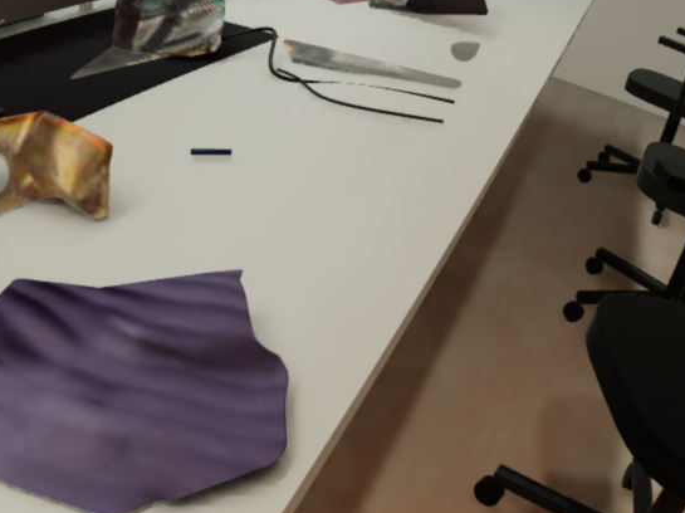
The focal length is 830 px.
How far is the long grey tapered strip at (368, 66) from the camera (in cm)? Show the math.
Real size ≈ 26.8 cm
Endpoints: (285, 48), (459, 86)
Size in the image = √((459 − 285)² + (86 − 48)²) = 178 px
Depth = focal length × real size ÷ size in the image = 830 × 26.8 ÷ 178 = 125.0 cm
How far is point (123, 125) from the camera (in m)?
0.836
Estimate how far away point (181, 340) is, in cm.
48.3
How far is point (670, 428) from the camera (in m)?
1.023
